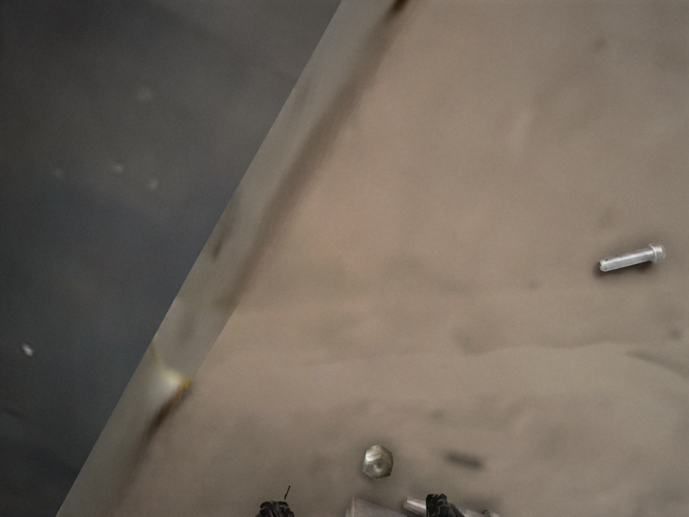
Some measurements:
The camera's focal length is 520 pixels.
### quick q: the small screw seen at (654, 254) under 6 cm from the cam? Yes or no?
No.

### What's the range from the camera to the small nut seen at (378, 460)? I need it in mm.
Along the camera's viewing axis, the small nut seen at (378, 460) is 117 mm out.

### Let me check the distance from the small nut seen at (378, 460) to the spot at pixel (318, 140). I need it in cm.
The spot at pixel (318, 140) lies at a distance from the small nut seen at (378, 460) of about 7.1 cm.

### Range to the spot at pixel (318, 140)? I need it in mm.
The z-distance from the camera to the spot at pixel (318, 140) is 102 mm.

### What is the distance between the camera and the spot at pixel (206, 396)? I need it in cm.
From the viewpoint of this photo, the spot at pixel (206, 396) is 11.8 cm away.

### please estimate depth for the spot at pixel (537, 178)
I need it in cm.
From the lens, the spot at pixel (537, 178) is about 10.1 cm away.

